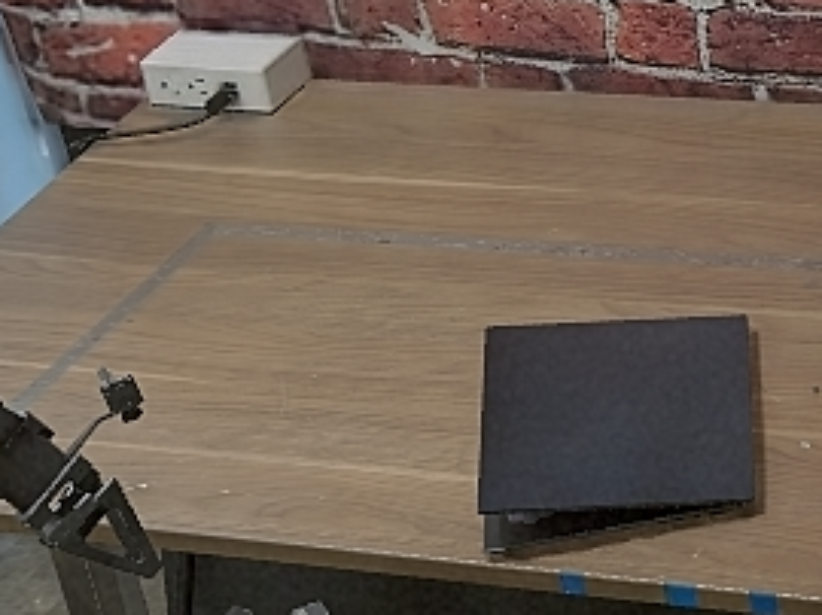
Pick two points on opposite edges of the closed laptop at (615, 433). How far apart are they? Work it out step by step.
True span ≈ 21.1 cm
Edge pixels: (481, 440), (751, 427)
Apparent span = √((751 − 481)² + (440 − 427)²) = 270 px
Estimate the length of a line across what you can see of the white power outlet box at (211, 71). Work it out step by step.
True span ≈ 16.0 cm
Edge pixels: (140, 67), (313, 77)
Apparent span = √((313 − 140)² + (77 − 67)²) = 173 px
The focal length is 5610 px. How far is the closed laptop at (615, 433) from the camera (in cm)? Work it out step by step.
Depth = focal length × true span ÷ apparent span = 5610 × 21.1 ÷ 270 = 438.4 cm
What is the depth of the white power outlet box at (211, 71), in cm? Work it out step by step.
Depth = focal length × true span ÷ apparent span = 5610 × 16.0 ÷ 173 = 518.8 cm
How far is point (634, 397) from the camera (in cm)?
443.5
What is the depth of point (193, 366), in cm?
470.9
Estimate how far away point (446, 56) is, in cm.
509.1
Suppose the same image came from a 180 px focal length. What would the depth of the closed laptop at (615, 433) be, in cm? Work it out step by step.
Depth = focal length × true span ÷ apparent span = 180 × 21.1 ÷ 270 = 14.1 cm
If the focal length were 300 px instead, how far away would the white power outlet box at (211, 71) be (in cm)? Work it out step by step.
Depth = focal length × true span ÷ apparent span = 300 × 16.0 ÷ 173 = 27.7 cm
